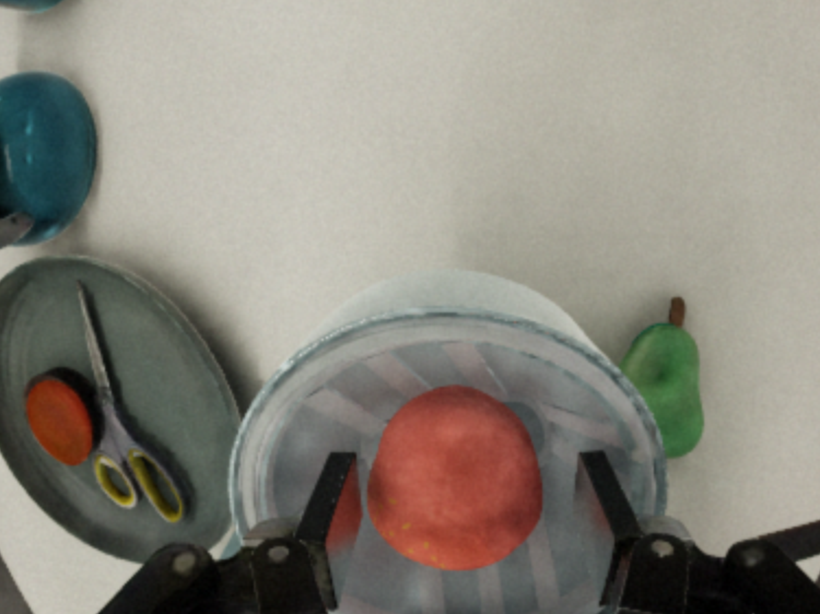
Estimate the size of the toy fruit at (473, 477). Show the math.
Actual size ≈ 4.7 cm
Edge pixels: (370, 477), (540, 477)
Apparent size = 540 - 370 = 170 px
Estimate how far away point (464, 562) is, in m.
0.121
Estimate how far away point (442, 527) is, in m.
0.117
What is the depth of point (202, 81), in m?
0.262
